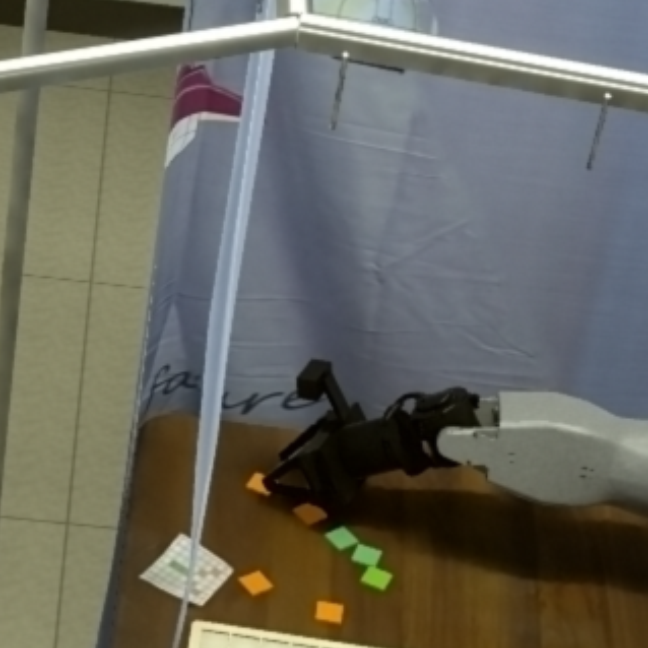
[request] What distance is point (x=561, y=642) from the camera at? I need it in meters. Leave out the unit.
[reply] 2.52
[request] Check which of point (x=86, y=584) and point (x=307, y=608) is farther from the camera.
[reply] point (x=86, y=584)
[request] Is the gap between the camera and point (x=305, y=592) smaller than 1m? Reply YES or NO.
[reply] NO
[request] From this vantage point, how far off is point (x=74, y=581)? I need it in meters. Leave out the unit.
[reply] 3.55
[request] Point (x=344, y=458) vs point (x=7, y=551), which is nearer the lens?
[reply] point (x=344, y=458)
